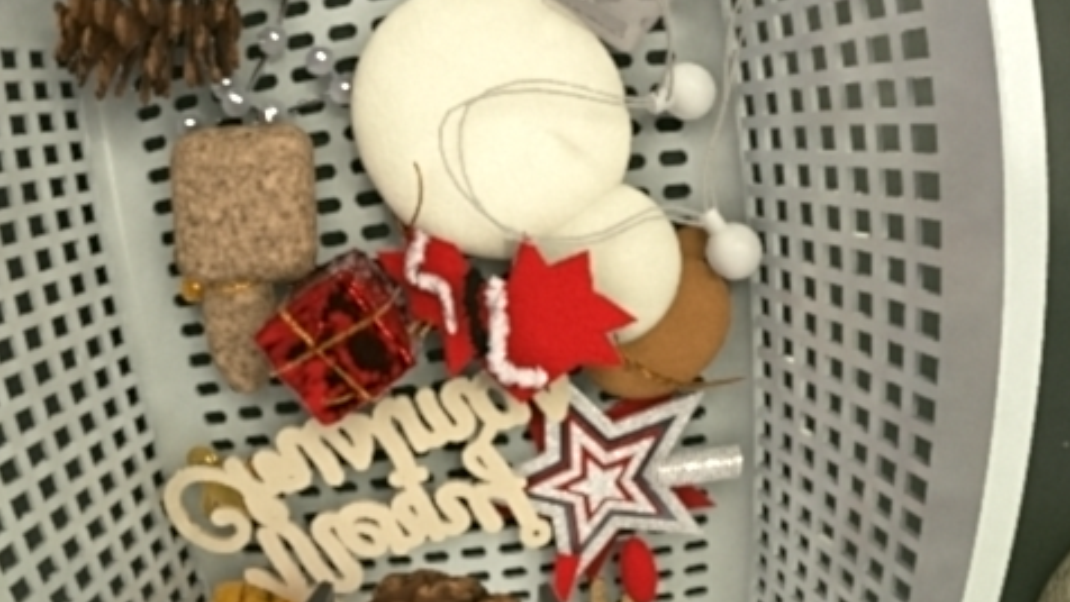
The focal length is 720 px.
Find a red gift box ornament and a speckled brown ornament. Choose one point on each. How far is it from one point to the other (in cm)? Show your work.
Red gift box ornament: at (324, 349), depth ~ 18.9 cm
Speckled brown ornament: at (214, 183), depth ~ 19.1 cm
Difference in the image plane ~ 5.9 cm
Depth difference = 19.1 - 18.9 = 0.2 cm
Distance = sqrt(difference in the image plane**2 + depth difference**2) = sqrt(5.9**2 + 0.2**2) = 5.9 cm
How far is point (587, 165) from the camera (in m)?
0.191
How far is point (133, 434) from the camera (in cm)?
22.0
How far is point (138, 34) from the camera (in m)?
0.164
